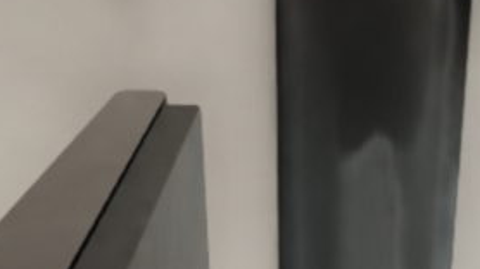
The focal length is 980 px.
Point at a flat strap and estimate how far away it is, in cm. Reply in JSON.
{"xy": [342, 166], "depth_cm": 11.2}
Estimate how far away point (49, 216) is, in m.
0.062
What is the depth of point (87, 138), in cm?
7.4
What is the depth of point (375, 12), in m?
0.104
